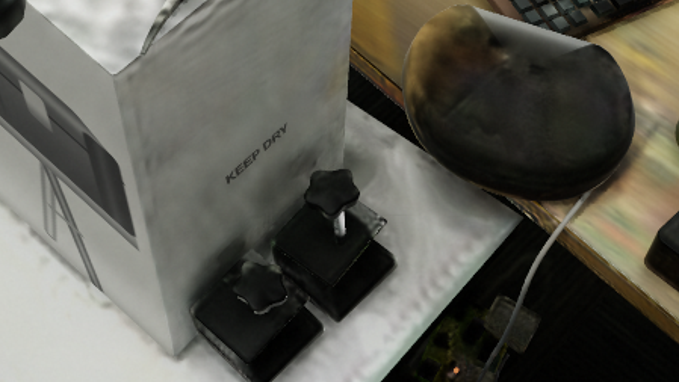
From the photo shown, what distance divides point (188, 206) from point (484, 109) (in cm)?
28.0

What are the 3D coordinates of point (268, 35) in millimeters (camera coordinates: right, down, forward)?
(-53, -115, 821)

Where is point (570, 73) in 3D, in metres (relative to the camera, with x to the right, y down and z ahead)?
(0.209, -0.106, 1.008)

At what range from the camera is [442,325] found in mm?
1719

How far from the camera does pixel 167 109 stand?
763 mm

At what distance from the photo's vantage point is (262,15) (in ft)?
2.616

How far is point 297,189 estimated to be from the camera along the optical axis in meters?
1.034

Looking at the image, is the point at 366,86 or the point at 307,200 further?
the point at 366,86

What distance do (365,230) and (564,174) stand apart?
190 millimetres

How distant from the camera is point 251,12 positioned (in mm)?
783

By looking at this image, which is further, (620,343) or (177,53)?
(620,343)

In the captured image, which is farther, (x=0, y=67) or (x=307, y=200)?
(x=307, y=200)

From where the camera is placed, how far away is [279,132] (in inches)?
36.59

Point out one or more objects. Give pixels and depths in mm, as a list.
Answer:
- black clamp (316, 243): 1019 mm
- black case (492, 127): 965 mm

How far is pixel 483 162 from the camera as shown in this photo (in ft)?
3.163

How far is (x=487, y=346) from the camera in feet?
5.575

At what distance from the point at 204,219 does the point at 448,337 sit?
86.9cm

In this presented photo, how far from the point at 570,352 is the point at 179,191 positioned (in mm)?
1054
